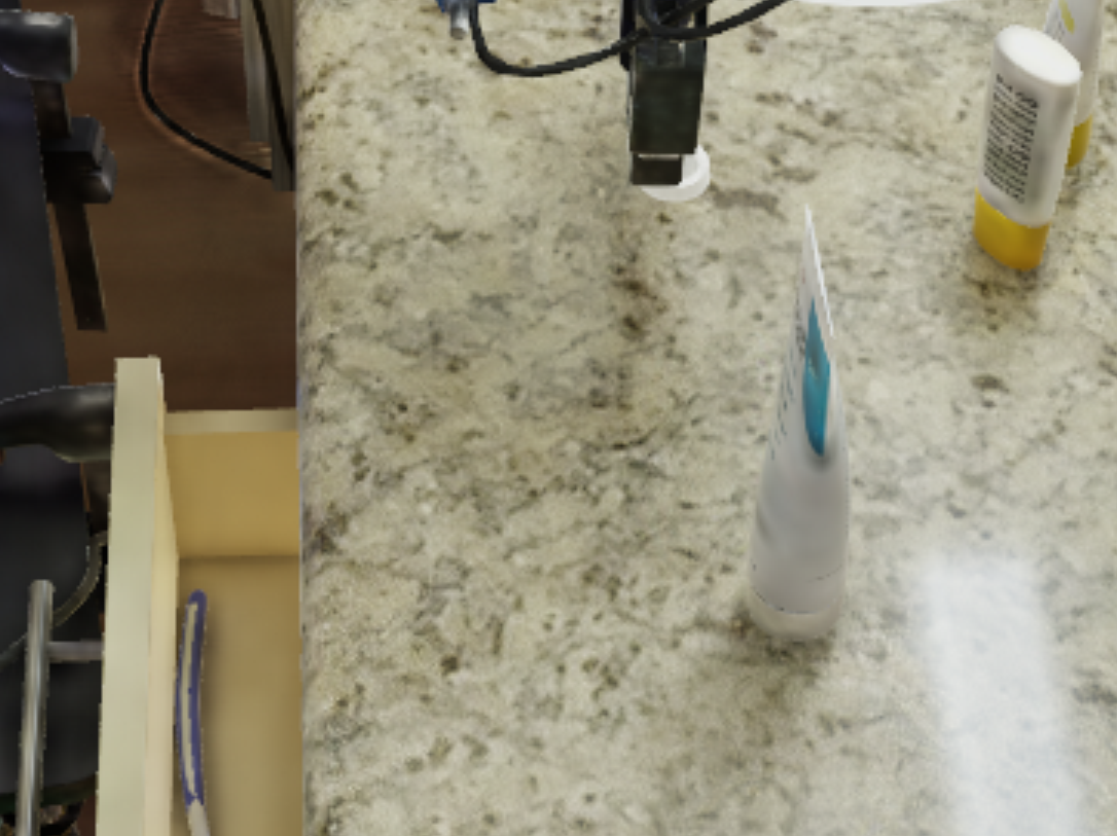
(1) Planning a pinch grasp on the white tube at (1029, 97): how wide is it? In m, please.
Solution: Something like 0.04 meters.
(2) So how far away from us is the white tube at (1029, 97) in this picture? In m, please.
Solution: Around 1.31 meters.
